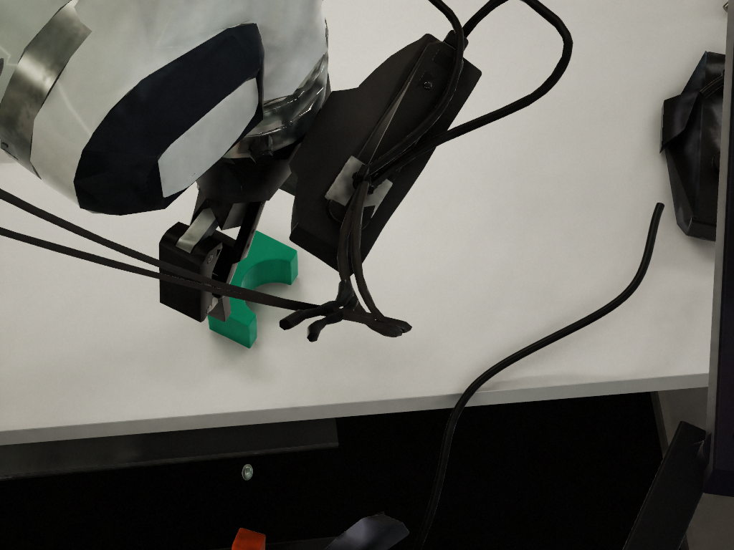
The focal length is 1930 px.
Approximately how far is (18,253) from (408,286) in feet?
0.796

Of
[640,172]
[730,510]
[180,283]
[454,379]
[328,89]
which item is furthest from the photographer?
[730,510]

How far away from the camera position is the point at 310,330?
2.697 ft

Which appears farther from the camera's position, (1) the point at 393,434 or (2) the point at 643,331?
(1) the point at 393,434

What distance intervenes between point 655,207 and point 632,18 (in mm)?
182

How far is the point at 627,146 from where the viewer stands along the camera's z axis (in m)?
1.248

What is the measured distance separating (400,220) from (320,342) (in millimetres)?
100

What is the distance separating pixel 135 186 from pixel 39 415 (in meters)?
0.345

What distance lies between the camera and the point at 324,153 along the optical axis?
0.958 m

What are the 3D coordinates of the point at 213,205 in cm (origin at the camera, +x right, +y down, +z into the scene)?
(-8.1, -3.7, 101.9)

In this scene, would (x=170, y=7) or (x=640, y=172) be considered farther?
(x=640, y=172)

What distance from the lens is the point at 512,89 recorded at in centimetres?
126.7

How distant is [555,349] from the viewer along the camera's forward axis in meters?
1.174

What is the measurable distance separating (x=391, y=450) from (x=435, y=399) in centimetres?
82.7

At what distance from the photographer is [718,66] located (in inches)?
49.24

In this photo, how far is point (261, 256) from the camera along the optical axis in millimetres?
1164

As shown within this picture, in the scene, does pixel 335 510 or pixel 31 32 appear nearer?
pixel 31 32

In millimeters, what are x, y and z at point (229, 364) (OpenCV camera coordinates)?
(-83, 54, 1164)

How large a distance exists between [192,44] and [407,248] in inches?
15.76

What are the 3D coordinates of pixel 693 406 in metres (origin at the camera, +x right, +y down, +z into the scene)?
(0.335, 0.135, 1.979)

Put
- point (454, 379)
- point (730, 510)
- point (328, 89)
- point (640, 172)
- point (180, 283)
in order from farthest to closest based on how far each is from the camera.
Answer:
point (730, 510) > point (640, 172) > point (454, 379) > point (328, 89) > point (180, 283)

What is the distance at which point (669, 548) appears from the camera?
76.2 cm

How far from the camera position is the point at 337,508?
1.951 meters
